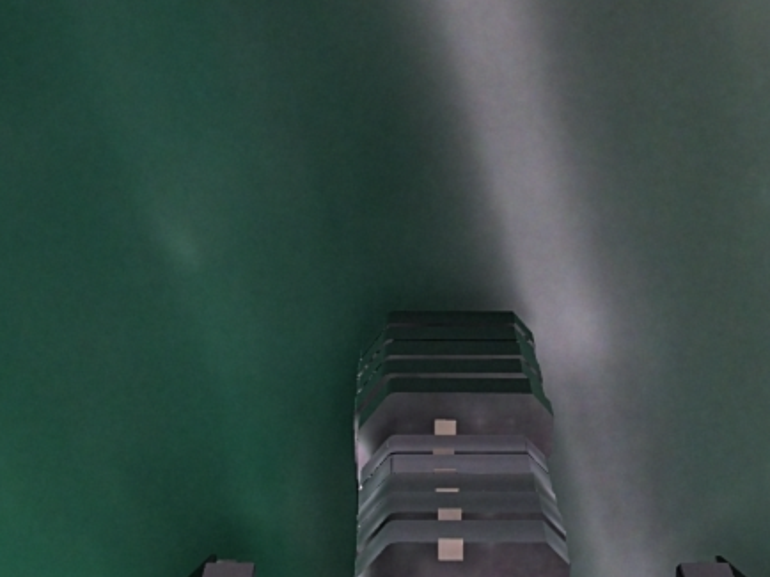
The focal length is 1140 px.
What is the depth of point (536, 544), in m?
0.110
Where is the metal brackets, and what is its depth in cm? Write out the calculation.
Location: (508, 409)
Edge pixels: (356, 439), (551, 403)
Apparent size = sqrt((551 - 356)^2 + (439 - 403)^2) = 198 px
True size: about 2.3 cm
Distance from the camera = focal length * true size / apparent size = 1140 * 2.3 / 198 = 13.2 cm
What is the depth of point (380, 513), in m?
0.116
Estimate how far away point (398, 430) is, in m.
0.130
